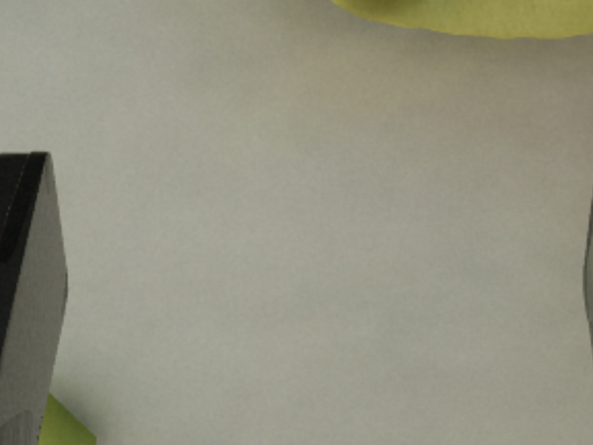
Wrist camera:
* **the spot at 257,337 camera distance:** 14.4 inches.
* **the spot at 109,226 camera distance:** 13.4 inches.
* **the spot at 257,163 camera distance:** 12.9 inches.
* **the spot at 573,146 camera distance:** 12.8 inches.
